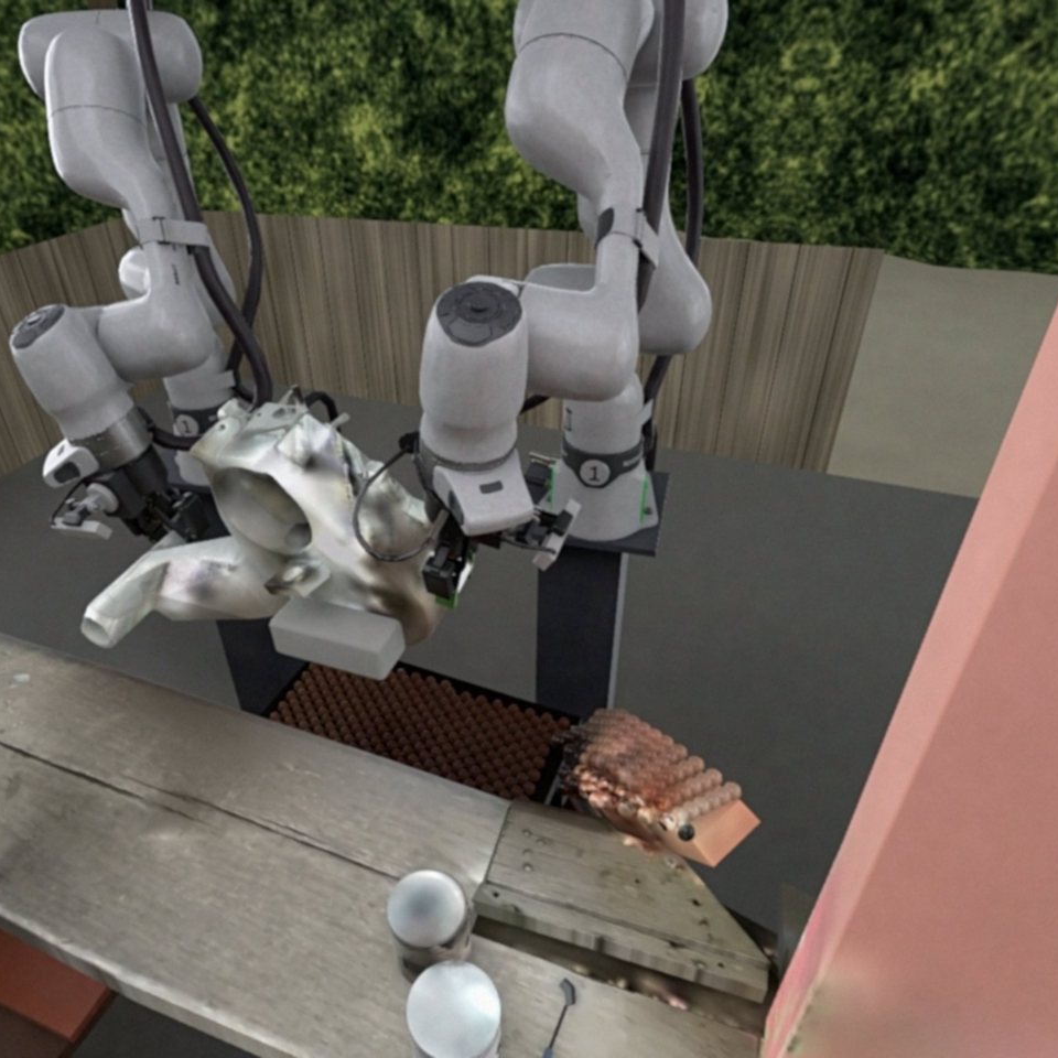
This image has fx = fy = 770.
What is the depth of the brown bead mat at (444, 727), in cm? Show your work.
Actual size: about 44.9 cm
Edge pixels: (304, 681), (544, 761)
Size in pixels = sqrt((544 - 304)^2 + (761 - 681)^2) = 253 px
Depth = focal length * actual size / size in pixels = 770 * 44.9 / 253 = 136.7 cm
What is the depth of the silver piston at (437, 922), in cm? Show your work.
Actual size: about 6.5 cm
Edge pixels: (390, 932), (468, 916)
Size in pixels = sqrt((468 - 390)^2 + (932 - 916)^2) = 80 px
Depth = focal length * actual size / size in pixels = 770 * 6.5 / 80 = 62.6 cm
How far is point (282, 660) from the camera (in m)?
1.69
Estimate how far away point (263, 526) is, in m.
0.92
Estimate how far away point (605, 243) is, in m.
0.69
